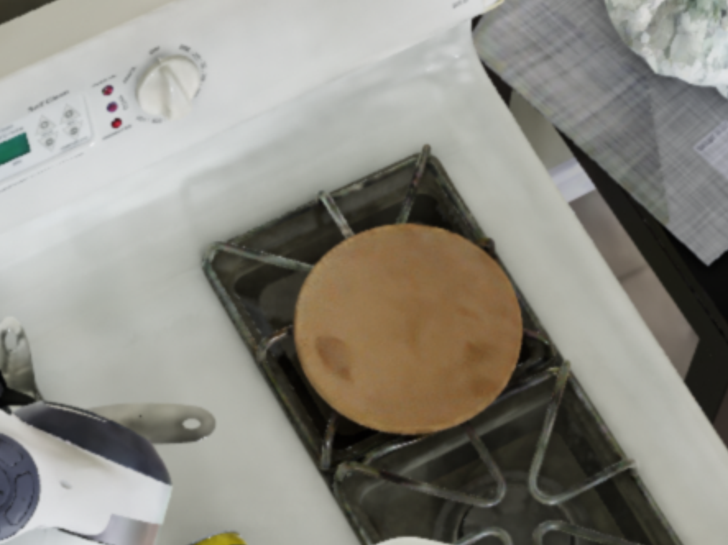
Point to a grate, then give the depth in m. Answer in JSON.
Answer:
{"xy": [533, 476], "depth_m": 2.164}

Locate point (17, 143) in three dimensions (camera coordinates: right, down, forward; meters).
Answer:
(-0.260, -0.097, 2.083)

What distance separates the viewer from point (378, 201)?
2.308 meters

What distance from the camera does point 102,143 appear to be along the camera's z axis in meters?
2.123

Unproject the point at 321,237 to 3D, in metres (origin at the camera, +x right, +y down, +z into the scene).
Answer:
(-0.035, -0.029, 2.305)

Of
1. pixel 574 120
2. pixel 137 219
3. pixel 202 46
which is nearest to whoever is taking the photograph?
pixel 202 46

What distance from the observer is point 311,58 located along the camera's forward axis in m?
2.174

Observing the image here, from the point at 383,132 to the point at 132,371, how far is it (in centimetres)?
30.2

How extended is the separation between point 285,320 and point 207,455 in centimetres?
14.5

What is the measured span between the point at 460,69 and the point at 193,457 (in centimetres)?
41.2

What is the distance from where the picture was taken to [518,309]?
221.8cm

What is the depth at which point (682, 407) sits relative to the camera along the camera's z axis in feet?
7.285

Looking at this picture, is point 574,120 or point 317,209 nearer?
point 317,209

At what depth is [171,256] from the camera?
2280mm

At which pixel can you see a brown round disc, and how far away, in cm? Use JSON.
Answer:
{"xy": [393, 353], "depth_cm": 219.7}

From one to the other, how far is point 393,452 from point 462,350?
98 mm

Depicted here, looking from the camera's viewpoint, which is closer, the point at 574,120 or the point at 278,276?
the point at 278,276

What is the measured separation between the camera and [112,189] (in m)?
2.258

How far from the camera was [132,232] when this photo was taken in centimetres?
228.3
